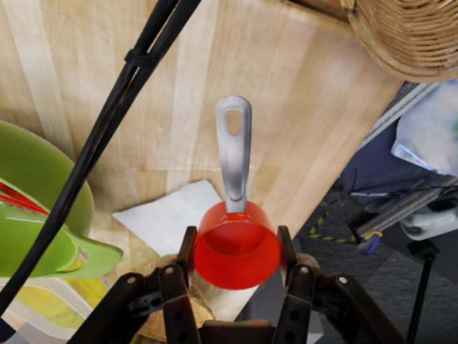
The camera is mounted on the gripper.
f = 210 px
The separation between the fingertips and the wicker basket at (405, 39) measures 18 centimetres.
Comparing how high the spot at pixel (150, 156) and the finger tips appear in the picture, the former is higher.
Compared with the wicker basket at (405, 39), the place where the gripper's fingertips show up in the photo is lower.
